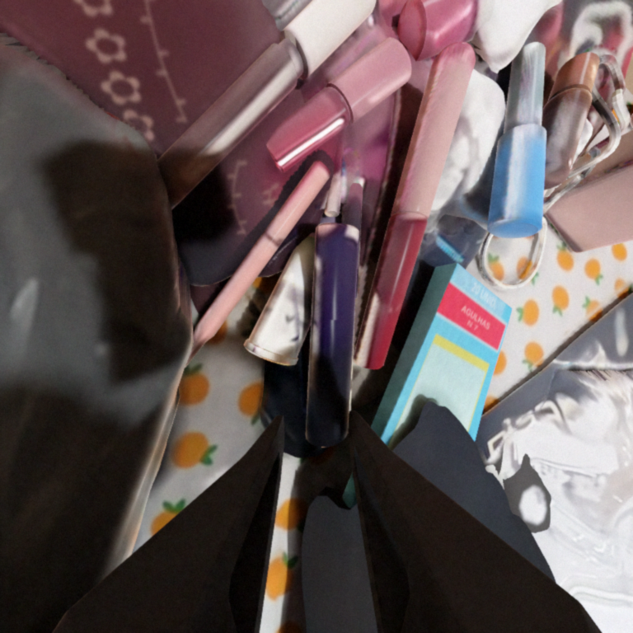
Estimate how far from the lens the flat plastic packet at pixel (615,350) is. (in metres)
Maybe 0.175 metres.
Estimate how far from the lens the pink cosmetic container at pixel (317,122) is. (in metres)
Maybe 0.087 metres.
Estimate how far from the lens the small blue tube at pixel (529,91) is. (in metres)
Maybe 0.099 metres.
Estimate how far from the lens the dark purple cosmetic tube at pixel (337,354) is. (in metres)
Maybe 0.092 metres.
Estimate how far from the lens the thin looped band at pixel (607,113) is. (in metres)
Maybe 0.111 metres.
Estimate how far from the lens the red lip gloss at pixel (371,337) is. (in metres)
Maybe 0.106 metres.
